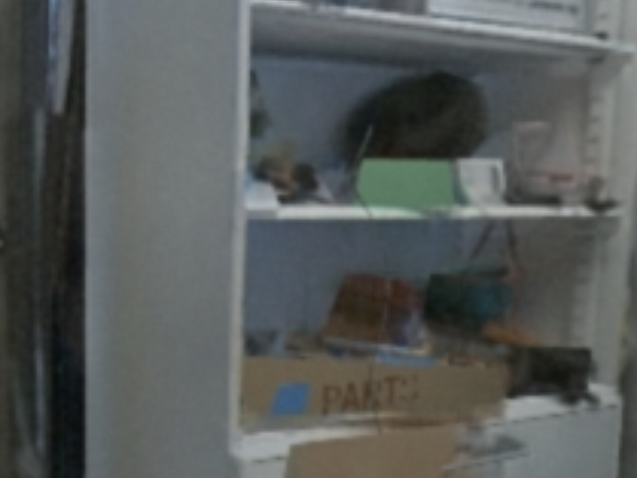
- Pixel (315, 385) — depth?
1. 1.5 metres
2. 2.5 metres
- 1. 1.5 metres
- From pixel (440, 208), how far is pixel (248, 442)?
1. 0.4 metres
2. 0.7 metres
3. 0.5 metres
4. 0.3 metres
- 3. 0.5 metres
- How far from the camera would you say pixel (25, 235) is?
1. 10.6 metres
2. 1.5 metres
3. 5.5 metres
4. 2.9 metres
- 2. 1.5 metres
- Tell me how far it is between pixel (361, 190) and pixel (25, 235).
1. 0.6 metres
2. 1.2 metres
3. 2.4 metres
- 1. 0.6 metres
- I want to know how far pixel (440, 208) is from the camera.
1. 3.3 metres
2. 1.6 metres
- 2. 1.6 metres
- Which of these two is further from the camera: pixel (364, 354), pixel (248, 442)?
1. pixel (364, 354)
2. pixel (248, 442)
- 1. pixel (364, 354)
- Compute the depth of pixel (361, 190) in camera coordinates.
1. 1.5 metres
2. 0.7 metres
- 1. 1.5 metres
